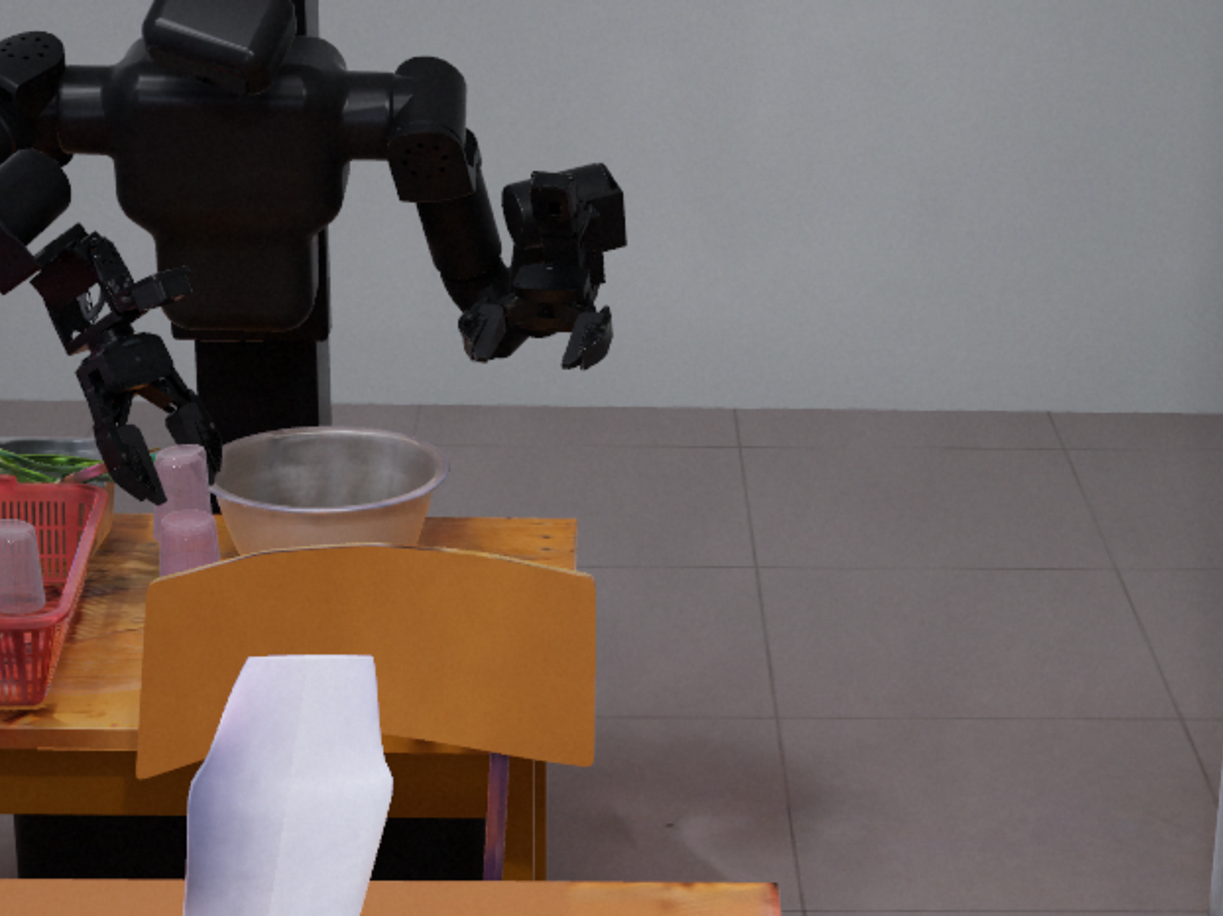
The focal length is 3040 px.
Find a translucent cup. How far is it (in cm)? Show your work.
Pixel: (4, 541)
Edges: (16, 518), (16, 612)
Apparent size = 612 - 518 = 94 px
Actual size ~ 10.1 cm
Depth = focal length * actual size / apparent size = 3040 * 10.1 / 94 = 326.6 cm
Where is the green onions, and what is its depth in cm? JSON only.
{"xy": [20, 474], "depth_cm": 337.4}
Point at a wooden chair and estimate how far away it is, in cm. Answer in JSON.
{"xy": [437, 612], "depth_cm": 286.6}
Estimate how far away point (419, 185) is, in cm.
344.2
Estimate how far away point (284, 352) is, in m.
3.700
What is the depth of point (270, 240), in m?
3.475
